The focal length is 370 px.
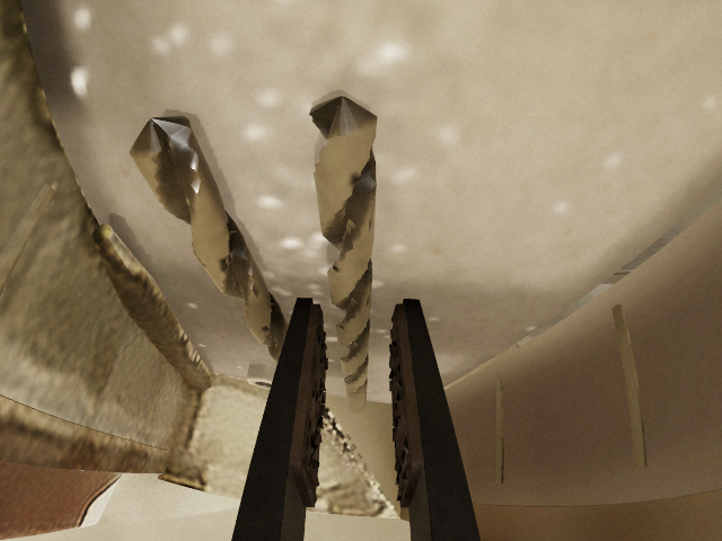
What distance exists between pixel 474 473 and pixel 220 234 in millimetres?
114

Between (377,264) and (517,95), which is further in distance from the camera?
(377,264)

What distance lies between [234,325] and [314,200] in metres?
0.073

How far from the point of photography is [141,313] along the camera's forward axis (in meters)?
0.091

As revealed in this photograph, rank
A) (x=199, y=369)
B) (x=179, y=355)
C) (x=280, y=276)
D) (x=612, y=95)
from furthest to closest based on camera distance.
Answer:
(x=199, y=369)
(x=179, y=355)
(x=280, y=276)
(x=612, y=95)

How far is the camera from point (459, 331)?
0.357 ft

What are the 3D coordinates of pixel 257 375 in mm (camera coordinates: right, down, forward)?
(-44, 45, 150)

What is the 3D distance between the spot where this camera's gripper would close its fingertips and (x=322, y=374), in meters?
0.015

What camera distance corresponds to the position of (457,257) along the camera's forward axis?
0.254ft

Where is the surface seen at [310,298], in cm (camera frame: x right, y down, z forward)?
(-1.3, 0.7, 9.5)

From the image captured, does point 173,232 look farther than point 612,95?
Yes

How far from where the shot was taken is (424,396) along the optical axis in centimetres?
6.9

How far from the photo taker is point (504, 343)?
0.374 feet

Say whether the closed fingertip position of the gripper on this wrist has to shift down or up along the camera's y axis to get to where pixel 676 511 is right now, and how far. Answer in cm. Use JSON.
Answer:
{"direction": "down", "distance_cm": 2.5}

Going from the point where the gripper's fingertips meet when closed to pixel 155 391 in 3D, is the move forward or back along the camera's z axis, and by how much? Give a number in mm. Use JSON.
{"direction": "forward", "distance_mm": 35}

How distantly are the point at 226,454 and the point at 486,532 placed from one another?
13.0cm

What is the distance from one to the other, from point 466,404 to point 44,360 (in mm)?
139

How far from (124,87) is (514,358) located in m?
0.123

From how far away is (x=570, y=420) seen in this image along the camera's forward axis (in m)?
0.078

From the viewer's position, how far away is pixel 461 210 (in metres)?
0.065

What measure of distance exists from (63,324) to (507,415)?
0.128 metres

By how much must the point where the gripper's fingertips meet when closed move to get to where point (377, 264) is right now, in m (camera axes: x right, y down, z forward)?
(0.004, -0.019, -0.019)

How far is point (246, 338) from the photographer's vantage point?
0.434 ft

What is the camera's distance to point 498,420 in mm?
109

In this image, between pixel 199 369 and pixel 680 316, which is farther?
pixel 199 369

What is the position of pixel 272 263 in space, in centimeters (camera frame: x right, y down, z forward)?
(-2.1, -0.2, 8.6)

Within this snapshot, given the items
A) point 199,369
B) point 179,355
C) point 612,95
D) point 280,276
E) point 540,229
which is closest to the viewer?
point 612,95
